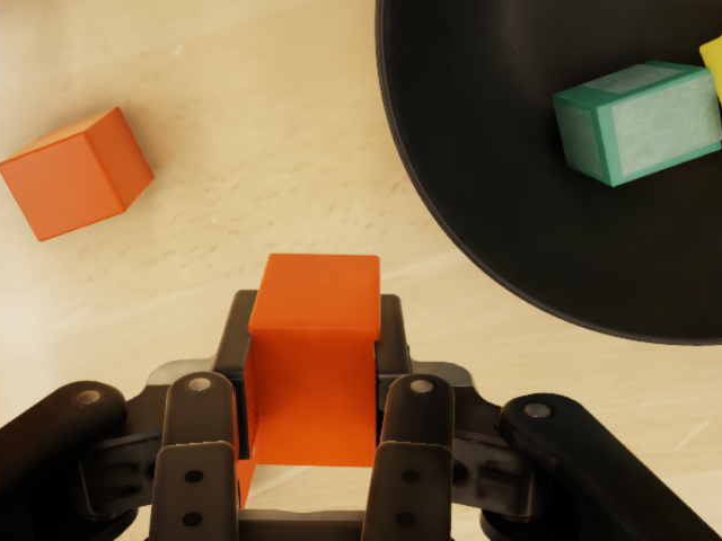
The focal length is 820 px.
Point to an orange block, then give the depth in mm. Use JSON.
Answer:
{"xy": [313, 307], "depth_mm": 175}

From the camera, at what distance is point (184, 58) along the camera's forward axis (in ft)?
0.88

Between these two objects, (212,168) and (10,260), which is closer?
(212,168)

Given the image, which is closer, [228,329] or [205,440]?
[205,440]

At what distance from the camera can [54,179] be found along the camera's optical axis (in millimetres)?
253

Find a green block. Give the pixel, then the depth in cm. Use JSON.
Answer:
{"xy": [648, 136], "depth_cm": 22.7}

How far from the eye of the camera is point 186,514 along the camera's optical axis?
0.11 meters

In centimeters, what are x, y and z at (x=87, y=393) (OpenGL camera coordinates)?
(-4.8, -2.2, -14.2)

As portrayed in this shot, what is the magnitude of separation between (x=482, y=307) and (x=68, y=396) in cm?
18.4

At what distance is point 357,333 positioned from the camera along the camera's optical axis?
6.60 inches

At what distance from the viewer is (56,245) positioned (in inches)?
11.79

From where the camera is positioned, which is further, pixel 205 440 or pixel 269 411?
pixel 269 411

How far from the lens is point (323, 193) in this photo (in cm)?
28.4

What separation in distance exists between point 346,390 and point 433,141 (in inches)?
3.34

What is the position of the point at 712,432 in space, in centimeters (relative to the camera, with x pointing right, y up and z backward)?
(13.5, -6.2, -31.6)

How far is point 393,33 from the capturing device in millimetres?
203

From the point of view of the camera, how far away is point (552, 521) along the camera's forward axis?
0.15 metres

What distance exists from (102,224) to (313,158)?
0.08 m
